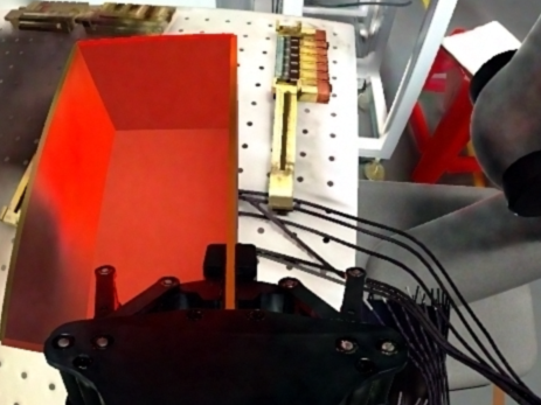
The additional distance from the camera to the jig at (42,12), beyond pixel (158,133), is 13.3 centimeters.
Between pixel (191,60) and the connector block at (300,74), the one lying at greater depth is the connector block at (300,74).
The jig at (42,12) lies at a distance from the connector block at (300,74) of about 33.8 centimeters.
Looking through the camera, pixel (37,28) is about 39.4 centimeters away.
